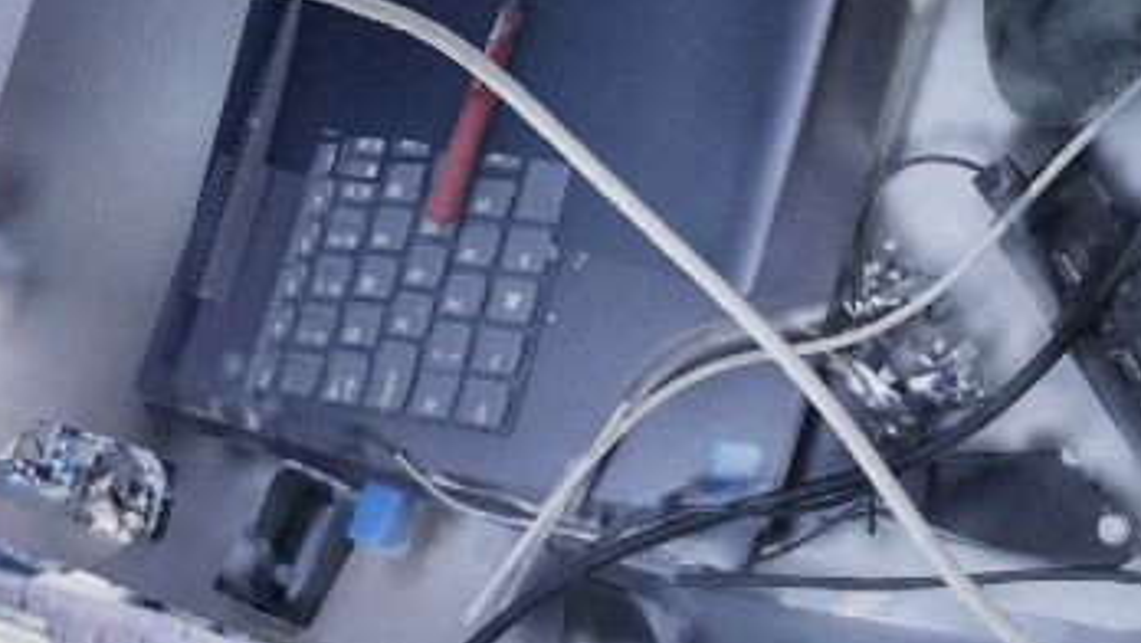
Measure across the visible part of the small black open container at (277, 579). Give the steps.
Physical size ~ 5.3 cm
Edge pixels: (259, 610), (330, 479)
Apparent size = sqrt((330 - 259)**2 + (610 - 479)**2) = 149 px
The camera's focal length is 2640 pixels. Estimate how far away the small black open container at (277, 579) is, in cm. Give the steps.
Distance from the camera = focal length * physical size / apparent size = 2640 * 5.3 / 149 = 93.9 cm
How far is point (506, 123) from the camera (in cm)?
96.2
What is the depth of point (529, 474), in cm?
91.3
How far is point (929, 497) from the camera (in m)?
0.862
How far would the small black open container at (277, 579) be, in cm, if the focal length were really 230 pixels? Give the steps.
Distance from the camera = focal length * physical size / apparent size = 230 * 5.3 / 149 = 8.2 cm
